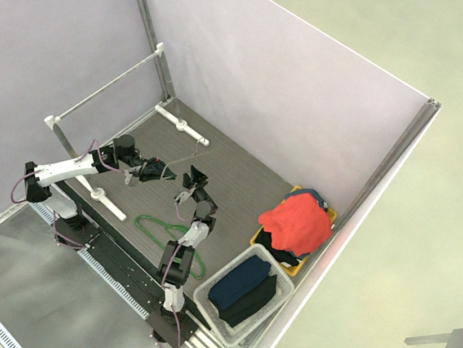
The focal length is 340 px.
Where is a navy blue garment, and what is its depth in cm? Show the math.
Position in the image: (231, 294)
Opposite edges: (214, 300), (267, 260)
Size in pixels = sqrt((267 - 214)**2 + (300 - 260)**2) = 66 px
Physical size ~ 26.7 cm
Distance = focal length * physical size / size in pixels = 340 * 26.7 / 66 = 137.5 cm
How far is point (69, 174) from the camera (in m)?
1.180
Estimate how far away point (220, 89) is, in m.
1.553
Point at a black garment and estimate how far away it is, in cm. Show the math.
Position in the image: (245, 310)
Opposite edges: (218, 313), (275, 292)
Size in pixels = sqrt((275 - 218)**2 + (313 - 292)**2) = 61 px
Physical size ~ 24.6 cm
Distance = focal length * physical size / size in pixels = 340 * 24.6 / 61 = 137.1 cm
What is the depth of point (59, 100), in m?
1.443
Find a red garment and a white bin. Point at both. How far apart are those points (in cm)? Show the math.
Red garment: at (301, 225), depth ~ 147.0 cm
White bin: at (199, 299), depth ~ 137.0 cm
Difference in the image plane ~ 49.9 cm
Depth difference = 147.0 - 137.0 = 10.0 cm
Straight-line distance = sqrt(difference in the image plane**2 + depth difference**2) = sqrt(49.9**2 + 10.0**2) = 50.9 cm
